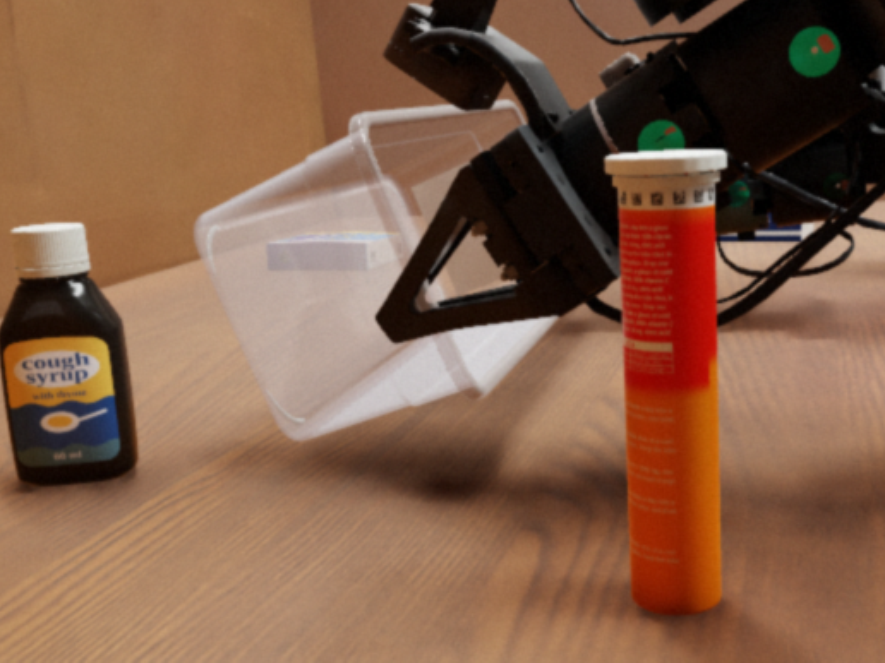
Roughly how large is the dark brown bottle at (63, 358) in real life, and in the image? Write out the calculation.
Physical size ≈ 9.4 cm
Edges: (52, 267), (79, 482)
Size in pixels = √((79 - 52)² + (482 - 267)²) = 217 px
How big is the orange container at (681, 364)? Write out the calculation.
Physical size ≈ 12.6 cm
Edges: (666, 188), (674, 614)
Size in pixels = √((674 - 666)² + (614 - 188)²) = 426 px
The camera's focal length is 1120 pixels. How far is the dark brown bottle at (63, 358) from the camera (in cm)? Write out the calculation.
Depth = focal length × physical size / size in pixels = 1120 × 9.4 / 217 = 48.5 cm
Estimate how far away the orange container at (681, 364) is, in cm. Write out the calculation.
Depth = focal length × physical size / size in pixels = 1120 × 12.6 / 426 = 33.1 cm
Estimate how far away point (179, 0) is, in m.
1.212
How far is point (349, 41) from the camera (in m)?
1.557
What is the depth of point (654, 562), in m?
0.331
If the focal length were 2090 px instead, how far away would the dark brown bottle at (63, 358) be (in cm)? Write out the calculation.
Depth = focal length × physical size / size in pixels = 2090 × 9.4 / 217 = 90.5 cm
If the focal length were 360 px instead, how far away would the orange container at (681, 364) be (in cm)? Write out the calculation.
Depth = focal length × physical size / size in pixels = 360 × 12.6 / 426 = 10.6 cm
